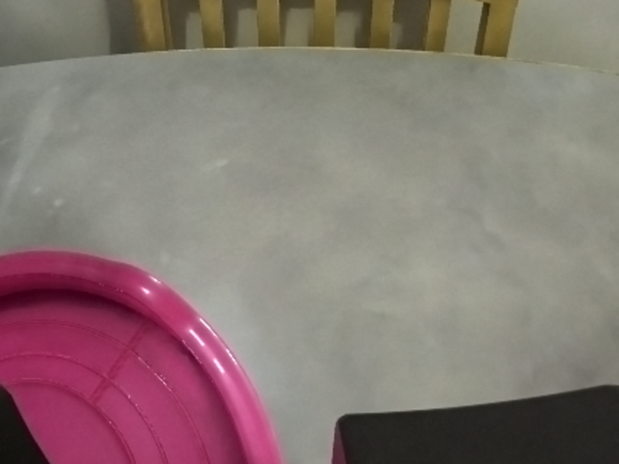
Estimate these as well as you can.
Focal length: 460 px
How far does the spot at pixel [554, 218] lie from the point of view of this shot?
Maybe 320 mm.
Give the depth of the spot at pixel [47, 178] relative to the camera.
That's 336 mm.
In this picture, how far from the camera is the spot at pixel [384, 207]?
Around 324 mm.
Check which of the spot at pixel [450, 82] and the spot at pixel [447, 339] is farther from the camera.
The spot at pixel [450, 82] lies farther out.
What's the depth to the spot at pixel [75, 323]?
It's about 154 mm away.
how far is it the spot at pixel [75, 323] to the spot at pixel [450, 82]
Roughly 378 mm in a straight line.
In three-dimensional space, how far apart are the spot at pixel [554, 218] and the spot at pixel [384, 207]?
My estimate is 134 mm.
Find the depth of the spot at pixel [219, 127].
It's roughly 368 mm from the lens.
